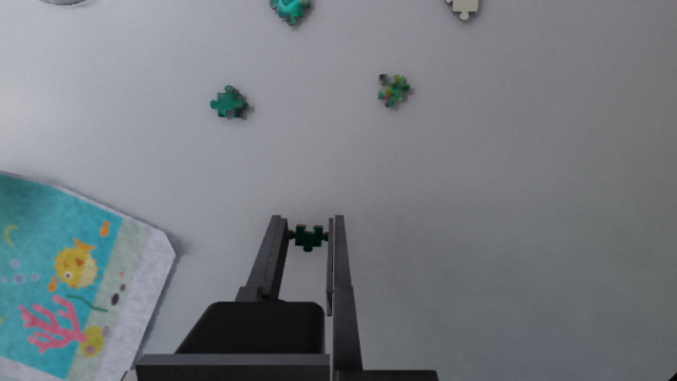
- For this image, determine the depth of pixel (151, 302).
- It's roughly 0.184 m from the lens.
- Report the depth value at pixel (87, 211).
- I'd say 0.173 m.
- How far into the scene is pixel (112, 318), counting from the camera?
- Depth: 0.186 m.
